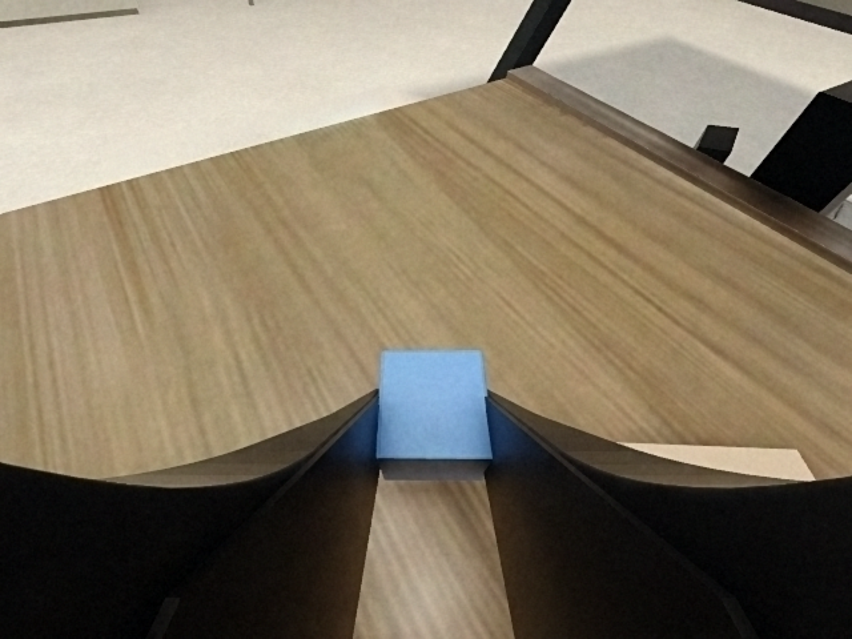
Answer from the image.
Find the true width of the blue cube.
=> About 28mm.
